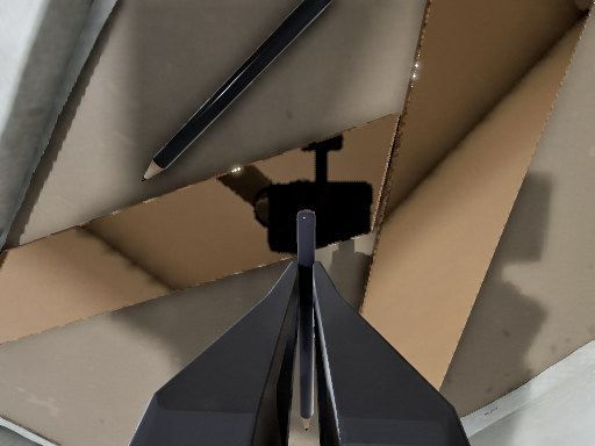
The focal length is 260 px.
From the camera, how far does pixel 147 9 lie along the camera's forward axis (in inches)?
4.52

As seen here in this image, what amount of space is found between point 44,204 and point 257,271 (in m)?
0.126

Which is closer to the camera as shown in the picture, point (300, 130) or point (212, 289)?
point (300, 130)

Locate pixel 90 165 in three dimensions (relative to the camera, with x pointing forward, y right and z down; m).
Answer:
(0.140, -0.110, -0.031)

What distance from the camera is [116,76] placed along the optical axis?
0.125 m

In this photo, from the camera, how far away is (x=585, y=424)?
0.217 metres

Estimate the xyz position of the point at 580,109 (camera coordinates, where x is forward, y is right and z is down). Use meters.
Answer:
(0.119, 0.128, -0.051)

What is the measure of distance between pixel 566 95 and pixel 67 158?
0.799 ft

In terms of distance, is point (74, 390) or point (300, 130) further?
point (74, 390)

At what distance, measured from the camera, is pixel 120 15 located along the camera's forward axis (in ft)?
0.381

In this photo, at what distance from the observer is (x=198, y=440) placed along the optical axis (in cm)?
3.8

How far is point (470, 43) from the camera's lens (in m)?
0.108

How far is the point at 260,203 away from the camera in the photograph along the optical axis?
0.137 m

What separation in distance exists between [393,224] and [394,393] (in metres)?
0.102

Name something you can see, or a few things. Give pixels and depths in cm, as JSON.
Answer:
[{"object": "black pencil", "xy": [281, 33], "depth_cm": 10.9}]

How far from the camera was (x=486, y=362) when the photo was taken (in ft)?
0.563

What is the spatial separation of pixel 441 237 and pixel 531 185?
0.164ft

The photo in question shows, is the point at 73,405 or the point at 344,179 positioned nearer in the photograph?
the point at 344,179
